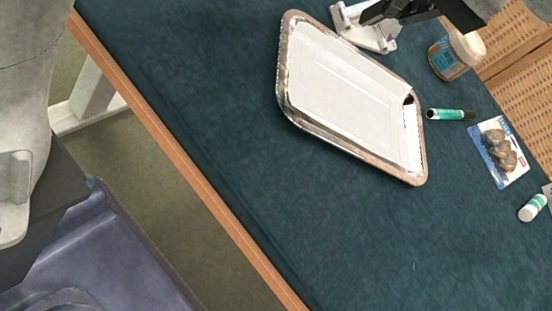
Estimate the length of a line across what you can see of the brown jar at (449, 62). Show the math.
Actual size ~ 7.1 cm
Opposite edges: (436, 42), (458, 76)
Size in pixels = sqrt((458 - 436)**2 + (76 - 42)**2) = 40 px
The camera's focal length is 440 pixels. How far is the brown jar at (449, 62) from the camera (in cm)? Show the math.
Distance = focal length * actual size / size in pixels = 440 * 7.1 / 40 = 78.1 cm
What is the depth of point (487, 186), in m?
0.76
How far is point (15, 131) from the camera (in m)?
0.23
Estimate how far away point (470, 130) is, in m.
0.79
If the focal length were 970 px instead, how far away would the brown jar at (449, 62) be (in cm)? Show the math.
Distance = focal length * actual size / size in pixels = 970 * 7.1 / 40 = 172.2 cm
